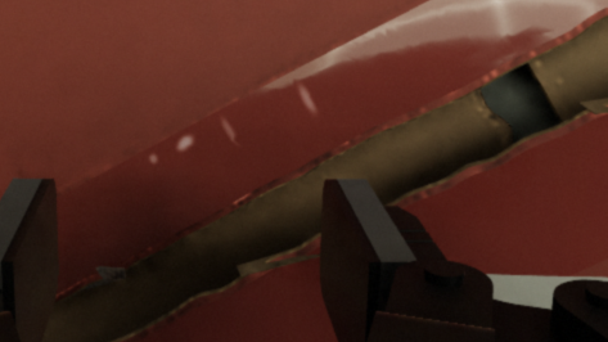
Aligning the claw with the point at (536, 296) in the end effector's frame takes 7.2 centimeters right and 2.4 centimeters down.
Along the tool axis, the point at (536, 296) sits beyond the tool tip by 2.6 centimeters.
